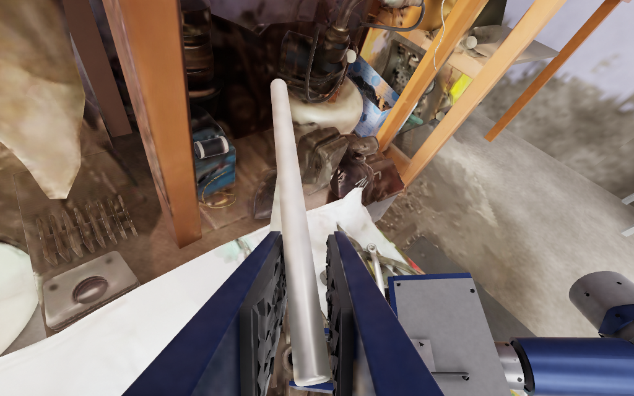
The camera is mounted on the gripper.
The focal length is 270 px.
> In three-dimensional space, how far apart are the surface at (x=254, y=130) and the finned metal block at (x=73, y=237), in cm?
50
> Find the depth of the finned metal block at (x=73, y=237). Give it in cm.
51
> How far away does the grey block at (x=327, y=157) sit from the point where this was shot, in cm?
65
> Is it more than 40 cm from the camera to the surface at (x=334, y=36)? (yes/no)
yes
> am i right that the surface at (x=394, y=95) is further from camera than the surface at (x=254, y=130)
(yes/no)
yes
> The surface at (x=29, y=26) or the surface at (x=93, y=276), which one's closer?
surface at (x=29, y=26)
> Which is nearer to the camera, would you say: the surface at (x=283, y=117) or the surface at (x=490, y=352)?
surface at (x=283, y=117)
